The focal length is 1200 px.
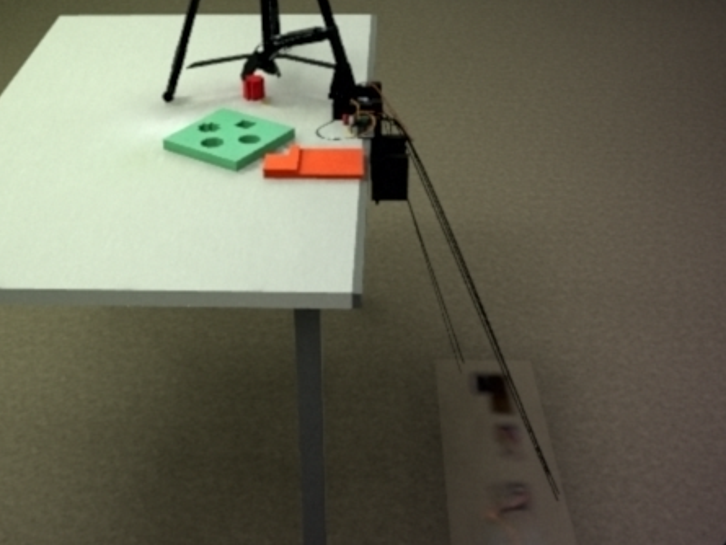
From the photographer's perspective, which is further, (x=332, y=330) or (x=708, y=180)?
(x=708, y=180)

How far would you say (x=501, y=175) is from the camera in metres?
3.728

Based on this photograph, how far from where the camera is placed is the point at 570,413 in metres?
2.690

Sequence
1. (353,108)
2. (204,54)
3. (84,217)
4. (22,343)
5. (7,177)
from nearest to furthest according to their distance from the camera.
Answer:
(84,217) < (7,177) < (353,108) < (204,54) < (22,343)

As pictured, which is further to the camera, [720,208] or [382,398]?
[720,208]

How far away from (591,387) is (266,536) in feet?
2.859

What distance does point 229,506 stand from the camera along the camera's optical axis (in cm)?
242.1

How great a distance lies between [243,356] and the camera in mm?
2883

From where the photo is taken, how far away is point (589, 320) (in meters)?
3.018

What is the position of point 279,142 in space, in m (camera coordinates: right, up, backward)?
(-0.151, 0.236, -2.173)

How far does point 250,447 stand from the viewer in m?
2.584

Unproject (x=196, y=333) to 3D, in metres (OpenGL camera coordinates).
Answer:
(-0.416, -0.153, -2.970)

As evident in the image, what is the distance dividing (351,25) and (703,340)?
3.742ft

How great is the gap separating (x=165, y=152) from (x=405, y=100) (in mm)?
2182

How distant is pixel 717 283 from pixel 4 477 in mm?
1861

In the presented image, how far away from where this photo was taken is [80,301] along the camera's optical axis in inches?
69.56

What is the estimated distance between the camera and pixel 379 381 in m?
2.797
